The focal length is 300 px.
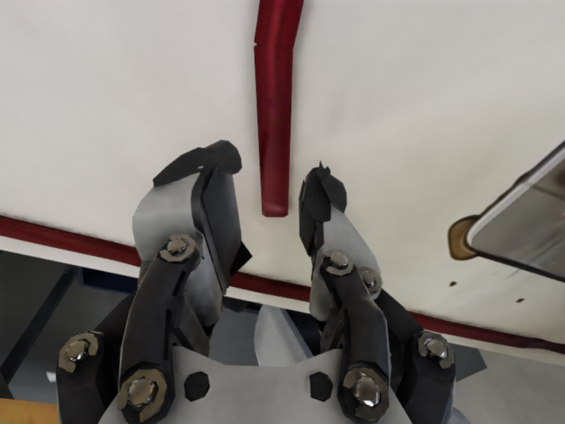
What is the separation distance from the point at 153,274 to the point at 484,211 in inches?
7.27

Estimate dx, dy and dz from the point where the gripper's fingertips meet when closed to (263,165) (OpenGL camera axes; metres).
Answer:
(-0.005, 0.010, -0.020)

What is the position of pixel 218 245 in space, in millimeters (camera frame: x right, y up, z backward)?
(-23, -12, -105)

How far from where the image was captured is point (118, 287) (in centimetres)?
120.7

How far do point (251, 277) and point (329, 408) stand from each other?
0.522 ft

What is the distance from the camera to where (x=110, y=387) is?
7.0 cm

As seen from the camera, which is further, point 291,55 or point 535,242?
point 535,242

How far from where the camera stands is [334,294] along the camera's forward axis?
0.259ft

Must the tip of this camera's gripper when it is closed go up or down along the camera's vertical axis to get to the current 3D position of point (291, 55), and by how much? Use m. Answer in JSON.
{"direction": "up", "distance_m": 0.048}

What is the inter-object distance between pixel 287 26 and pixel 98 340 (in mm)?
116

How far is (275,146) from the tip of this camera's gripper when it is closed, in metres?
0.021

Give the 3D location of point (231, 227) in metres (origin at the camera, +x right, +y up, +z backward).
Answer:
(-0.020, -0.006, -0.114)

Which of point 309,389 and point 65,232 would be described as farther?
point 65,232

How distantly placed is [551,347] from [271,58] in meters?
0.381

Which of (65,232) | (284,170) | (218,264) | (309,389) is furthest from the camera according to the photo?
(65,232)

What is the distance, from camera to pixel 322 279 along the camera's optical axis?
86mm

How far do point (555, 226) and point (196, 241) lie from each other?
0.712 ft

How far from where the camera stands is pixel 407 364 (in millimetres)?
75

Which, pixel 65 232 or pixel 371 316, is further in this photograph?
pixel 65 232

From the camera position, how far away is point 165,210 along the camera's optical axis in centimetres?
8.2

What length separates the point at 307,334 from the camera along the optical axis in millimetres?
649

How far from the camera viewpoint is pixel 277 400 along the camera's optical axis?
0.199 feet

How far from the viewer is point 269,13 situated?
0.105 meters

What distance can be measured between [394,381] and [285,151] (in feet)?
0.336

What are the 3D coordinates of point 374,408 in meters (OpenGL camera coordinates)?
(0.017, -0.036, -0.055)

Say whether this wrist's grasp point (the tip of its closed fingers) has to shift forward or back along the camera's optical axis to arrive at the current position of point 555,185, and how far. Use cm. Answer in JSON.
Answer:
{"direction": "forward", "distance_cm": 3.3}

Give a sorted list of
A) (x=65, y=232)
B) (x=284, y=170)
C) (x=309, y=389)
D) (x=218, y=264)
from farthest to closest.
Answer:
1. (x=65, y=232)
2. (x=284, y=170)
3. (x=218, y=264)
4. (x=309, y=389)
